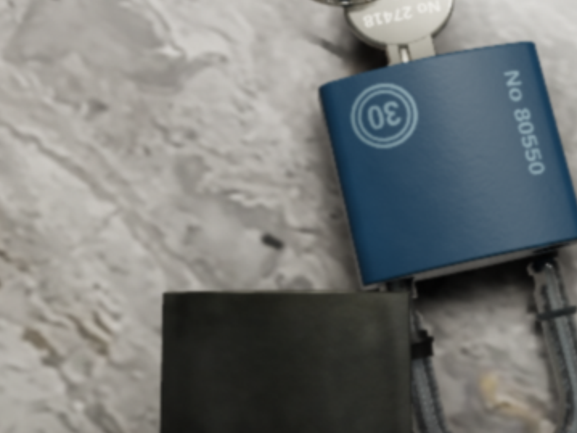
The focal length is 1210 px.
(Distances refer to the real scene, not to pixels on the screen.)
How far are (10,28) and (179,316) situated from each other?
8.1 cm

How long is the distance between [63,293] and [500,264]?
0.074 m

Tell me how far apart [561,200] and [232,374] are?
0.069 m

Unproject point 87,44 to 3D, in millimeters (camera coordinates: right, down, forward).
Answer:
(-36, -30, 213)

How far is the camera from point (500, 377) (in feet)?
0.670

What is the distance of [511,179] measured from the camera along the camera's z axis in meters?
0.194

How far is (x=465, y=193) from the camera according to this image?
193mm

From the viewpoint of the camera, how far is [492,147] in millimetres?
195

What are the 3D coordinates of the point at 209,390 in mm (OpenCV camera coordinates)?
(-10, 22, 155)

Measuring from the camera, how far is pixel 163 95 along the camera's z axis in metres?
0.212

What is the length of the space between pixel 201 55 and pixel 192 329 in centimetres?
7.1

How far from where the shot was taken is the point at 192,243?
0.207 m

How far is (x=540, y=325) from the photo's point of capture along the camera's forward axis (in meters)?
0.206

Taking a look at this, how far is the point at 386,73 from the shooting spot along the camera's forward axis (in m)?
0.197

